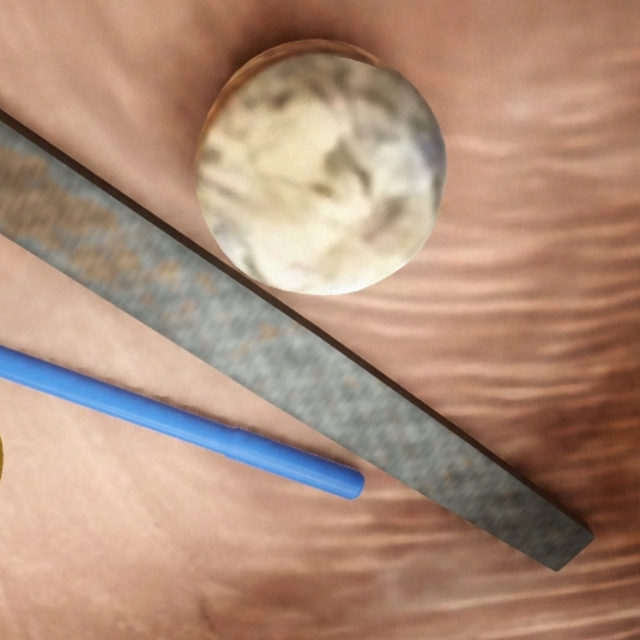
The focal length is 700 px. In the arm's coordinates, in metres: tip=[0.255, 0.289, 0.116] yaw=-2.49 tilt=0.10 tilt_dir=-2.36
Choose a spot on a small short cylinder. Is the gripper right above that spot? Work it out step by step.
Small short cylinder: at (299, 182)
Spot straight below the gripper: (305, 211)
Offset right in the picture ≈ -0.002 m
Offset up in the picture ≈ 0.006 m
Picture right, in the arm's axes = (cos(yaw), sin(yaw)) = (cos(-2.49), sin(-2.49)) = (-0.795, -0.606)
Picture up, in the arm's axes = (-sin(yaw), cos(yaw)) = (0.606, -0.795)
Move = offset right · picture right + offset up · picture up = -0.002 · (-0.795, -0.606) + 0.006 · (0.606, -0.795) = (0.005, -0.004) m
Target = tip + move = (0.255, 0.289) + (0.005, -0.004) = (0.260, 0.285) m
Distance to move = √(0.005² + (-0.004)²) = 0.006 m
Lined up (within 0.02 m)? 0.006 < 0.02, so yes
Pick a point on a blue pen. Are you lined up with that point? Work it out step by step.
Blue pen: at (67, 379)
Spot straight below the gripper: (305, 211)
Offset right in the picture ≈ -0.066 m
Offset up in the picture ≈ -0.057 m
Picture right, in the arm's axes = (cos(yaw), sin(yaw)) = (cos(-2.49), sin(-2.49)) = (-0.795, -0.606)
Picture up, in the arm's axes = (-sin(yaw), cos(yaw)) = (0.606, -0.795)
Move = offset right · picture right + offset up · picture up = -0.066 · (-0.795, -0.606) + (-0.057) · (0.606, -0.795) = (0.018, 0.085) m
Target = tip + move = (0.255, 0.289) + (0.018, 0.085) = (0.273, 0.374) m
Distance to move = √(0.018² + 0.085²) = 0.087 m
Lined up (within 0.02 m)? 0.087 ≥ 0.02, so no
